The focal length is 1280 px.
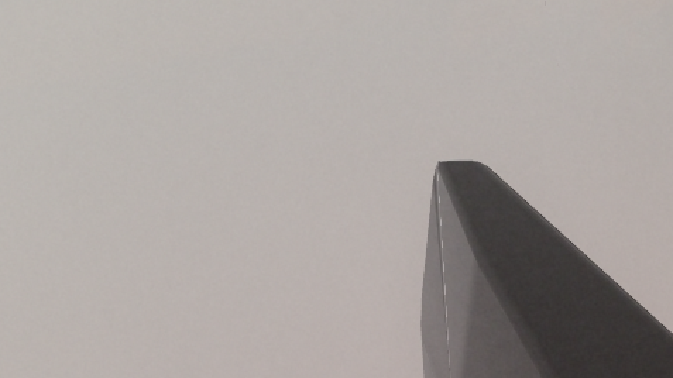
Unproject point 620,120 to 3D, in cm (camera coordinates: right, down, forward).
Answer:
(4.0, -1.0, 18.3)

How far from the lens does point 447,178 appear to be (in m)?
0.076

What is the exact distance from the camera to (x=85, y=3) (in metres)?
0.183

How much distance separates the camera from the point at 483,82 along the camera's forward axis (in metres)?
0.183

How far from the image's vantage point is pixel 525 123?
7.19 inches

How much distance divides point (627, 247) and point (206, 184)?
5.9cm

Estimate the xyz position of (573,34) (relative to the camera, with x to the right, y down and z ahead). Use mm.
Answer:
(34, -22, 185)

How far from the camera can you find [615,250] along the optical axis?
0.181 meters

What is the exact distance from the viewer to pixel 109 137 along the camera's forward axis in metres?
0.180

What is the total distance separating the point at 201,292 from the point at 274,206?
0.016 metres

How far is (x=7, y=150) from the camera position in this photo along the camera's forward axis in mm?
179

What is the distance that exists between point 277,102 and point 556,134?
0.130 feet

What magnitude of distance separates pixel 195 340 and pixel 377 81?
0.045 metres

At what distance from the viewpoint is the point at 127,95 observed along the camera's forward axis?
0.594ft

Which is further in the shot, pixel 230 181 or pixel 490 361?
pixel 230 181

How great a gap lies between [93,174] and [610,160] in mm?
73

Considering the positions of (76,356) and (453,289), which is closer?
(453,289)

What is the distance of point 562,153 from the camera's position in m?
0.182

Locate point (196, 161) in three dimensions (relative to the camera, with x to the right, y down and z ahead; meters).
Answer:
(-0.020, -0.004, 0.180)

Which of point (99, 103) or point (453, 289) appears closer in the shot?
point (453, 289)

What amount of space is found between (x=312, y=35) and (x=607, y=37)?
42mm
